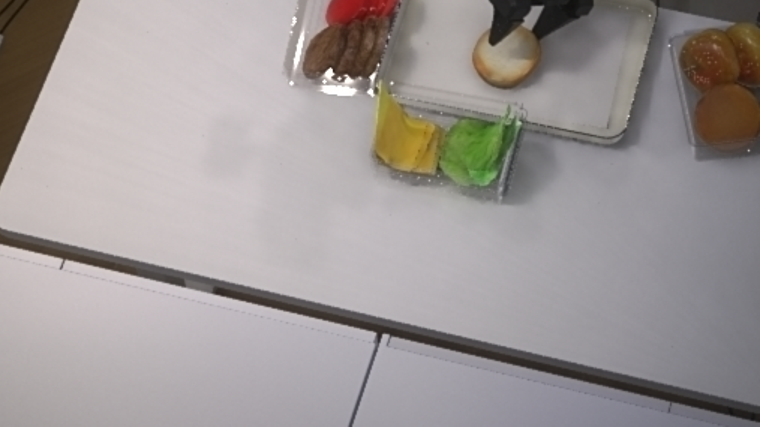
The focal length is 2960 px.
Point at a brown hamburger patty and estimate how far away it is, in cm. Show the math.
Position in the image: (368, 47)
Edges: (357, 76), (373, 15)
Size in the image = √((373 - 357)² + (76 - 15)²) = 63 px
Actual size ≈ 9.1 cm
Distance from the camera = focal length × actual size / size in the image = 2960 × 9.1 / 63 = 427.6 cm
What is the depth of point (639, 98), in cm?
421.0
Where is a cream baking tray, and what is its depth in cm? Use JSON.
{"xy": [640, 17], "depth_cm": 428.7}
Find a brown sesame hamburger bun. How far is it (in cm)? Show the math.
Position in the image: (706, 47)
Edges: (698, 32), (718, 85)
Size in the image = √((718 - 698)² + (85 - 32)²) = 57 px
Actual size ≈ 8.1 cm
Distance from the camera = focal length × actual size / size in the image = 2960 × 8.1 / 57 = 420.6 cm
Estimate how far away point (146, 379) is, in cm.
352.9
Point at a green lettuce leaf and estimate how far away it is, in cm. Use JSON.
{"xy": [489, 146], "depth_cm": 411.5}
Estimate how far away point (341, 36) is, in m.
4.219
